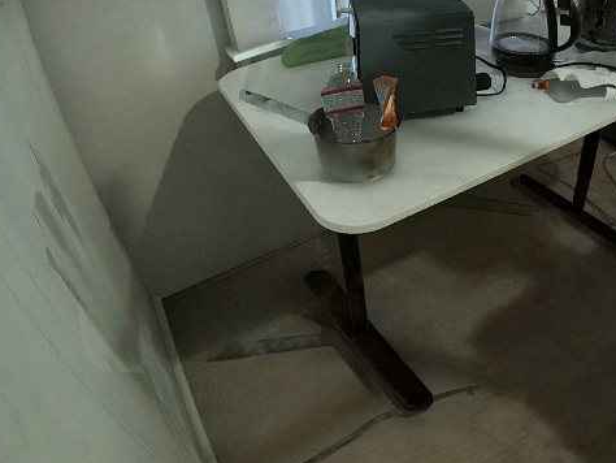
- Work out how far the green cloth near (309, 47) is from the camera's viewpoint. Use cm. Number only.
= 124.3
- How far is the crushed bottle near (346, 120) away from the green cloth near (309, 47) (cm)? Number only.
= 53.3
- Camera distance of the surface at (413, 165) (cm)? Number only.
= 80.7
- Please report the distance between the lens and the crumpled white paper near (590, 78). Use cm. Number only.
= 84.5
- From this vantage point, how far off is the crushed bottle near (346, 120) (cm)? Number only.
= 80.3
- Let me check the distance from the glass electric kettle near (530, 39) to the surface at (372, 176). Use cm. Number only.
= 51.5
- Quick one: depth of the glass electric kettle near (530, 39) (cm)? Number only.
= 94.4
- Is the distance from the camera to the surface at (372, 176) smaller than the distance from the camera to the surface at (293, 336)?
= yes
